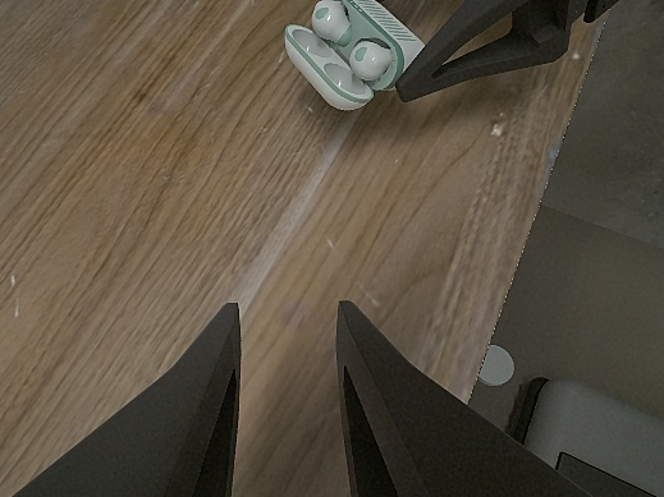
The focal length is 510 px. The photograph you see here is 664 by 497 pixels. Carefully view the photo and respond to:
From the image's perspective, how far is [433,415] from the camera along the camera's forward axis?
68 mm

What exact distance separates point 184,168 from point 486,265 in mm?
168

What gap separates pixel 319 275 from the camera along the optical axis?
25.0 cm

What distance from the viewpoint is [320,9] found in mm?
232

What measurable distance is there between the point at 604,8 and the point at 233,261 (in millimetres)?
206

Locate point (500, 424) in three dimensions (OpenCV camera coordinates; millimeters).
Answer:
(339, 358, 1054)

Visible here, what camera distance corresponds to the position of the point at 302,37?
249mm

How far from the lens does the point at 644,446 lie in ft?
2.806

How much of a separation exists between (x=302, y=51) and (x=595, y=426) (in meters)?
0.865

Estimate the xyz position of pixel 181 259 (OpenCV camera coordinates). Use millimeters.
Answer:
(-77, 6, 252)

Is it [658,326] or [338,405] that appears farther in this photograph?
[658,326]

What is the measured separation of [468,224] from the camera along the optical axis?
264mm

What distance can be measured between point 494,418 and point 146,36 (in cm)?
99.0

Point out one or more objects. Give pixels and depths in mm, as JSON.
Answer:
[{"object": "white earbud case", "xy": [332, 60], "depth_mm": 236}]

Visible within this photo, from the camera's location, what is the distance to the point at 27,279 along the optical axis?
0.246m

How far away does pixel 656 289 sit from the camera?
119.3 cm

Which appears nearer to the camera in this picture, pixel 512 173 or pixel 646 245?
pixel 512 173
